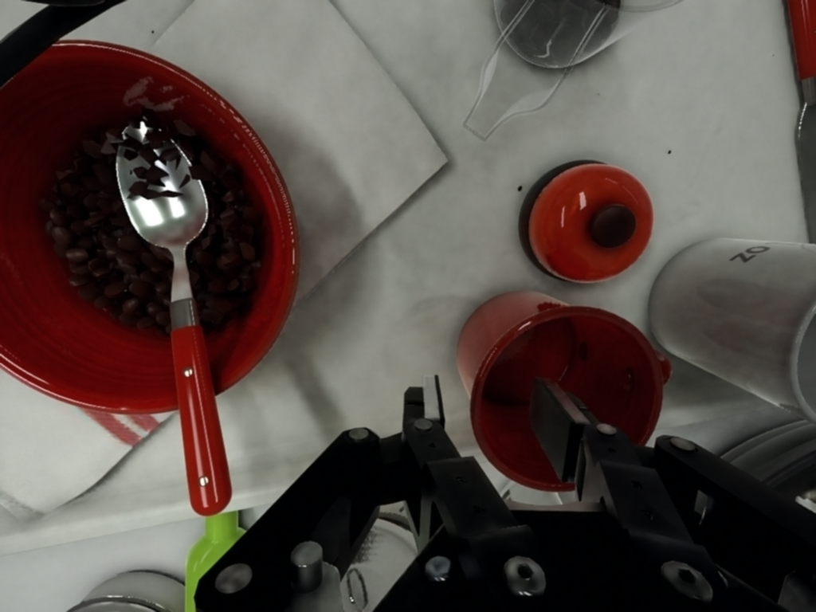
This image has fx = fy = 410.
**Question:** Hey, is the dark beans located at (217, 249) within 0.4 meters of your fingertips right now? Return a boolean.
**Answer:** True

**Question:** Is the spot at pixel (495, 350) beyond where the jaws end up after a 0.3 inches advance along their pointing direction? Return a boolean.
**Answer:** True

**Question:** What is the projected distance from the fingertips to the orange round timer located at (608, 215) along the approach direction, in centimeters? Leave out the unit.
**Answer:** 5.5

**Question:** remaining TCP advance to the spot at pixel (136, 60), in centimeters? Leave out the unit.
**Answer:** 3.2

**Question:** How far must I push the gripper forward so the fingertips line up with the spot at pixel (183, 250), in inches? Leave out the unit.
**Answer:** 2.4

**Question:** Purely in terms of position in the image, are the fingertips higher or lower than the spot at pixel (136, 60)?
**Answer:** Lower

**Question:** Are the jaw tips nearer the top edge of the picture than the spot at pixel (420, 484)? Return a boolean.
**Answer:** True

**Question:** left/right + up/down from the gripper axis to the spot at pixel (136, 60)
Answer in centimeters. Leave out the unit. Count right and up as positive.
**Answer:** (-14.2, 13.4)

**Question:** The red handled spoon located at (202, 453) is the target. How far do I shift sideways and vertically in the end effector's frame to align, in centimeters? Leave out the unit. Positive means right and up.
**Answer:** (-12.3, -3.1)

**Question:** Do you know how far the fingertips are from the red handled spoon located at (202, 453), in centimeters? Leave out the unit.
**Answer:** 12.7

